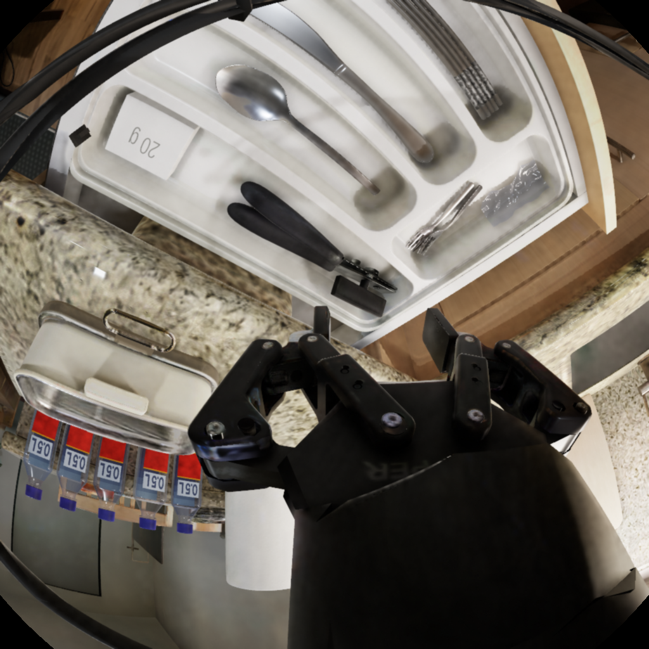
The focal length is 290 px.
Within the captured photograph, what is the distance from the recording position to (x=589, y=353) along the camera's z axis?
1.778 ft

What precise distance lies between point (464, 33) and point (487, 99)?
62 millimetres

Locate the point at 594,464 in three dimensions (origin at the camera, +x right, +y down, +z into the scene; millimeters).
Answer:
(726, 378, 476)

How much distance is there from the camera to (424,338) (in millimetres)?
166

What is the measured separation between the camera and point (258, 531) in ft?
1.397

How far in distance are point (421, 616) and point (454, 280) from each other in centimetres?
31.3

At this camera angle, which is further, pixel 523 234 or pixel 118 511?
pixel 118 511

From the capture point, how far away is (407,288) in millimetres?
321

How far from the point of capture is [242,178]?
226mm

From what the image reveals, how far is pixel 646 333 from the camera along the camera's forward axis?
41.7 centimetres

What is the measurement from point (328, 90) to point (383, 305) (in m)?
0.234

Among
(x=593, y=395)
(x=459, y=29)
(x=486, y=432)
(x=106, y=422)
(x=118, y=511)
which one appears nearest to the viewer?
(x=486, y=432)

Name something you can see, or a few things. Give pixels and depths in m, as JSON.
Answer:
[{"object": "table knife", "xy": [288, 26], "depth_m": 0.125}, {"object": "black handled utensil", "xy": [285, 222], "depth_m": 0.247}, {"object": "rectangular container", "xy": [91, 367], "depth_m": 0.171}, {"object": "teaspoon", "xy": [250, 98], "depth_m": 0.169}, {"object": "steel chopstick", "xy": [472, 70], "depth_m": 0.146}, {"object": "wooden drawer", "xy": [586, 135], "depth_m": 0.130}]

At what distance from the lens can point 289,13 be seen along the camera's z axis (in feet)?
0.382

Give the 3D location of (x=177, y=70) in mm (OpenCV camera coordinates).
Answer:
(-111, -192, 139)

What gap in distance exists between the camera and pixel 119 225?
244 mm

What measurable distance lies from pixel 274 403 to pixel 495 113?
0.284m

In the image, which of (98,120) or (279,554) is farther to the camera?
(279,554)
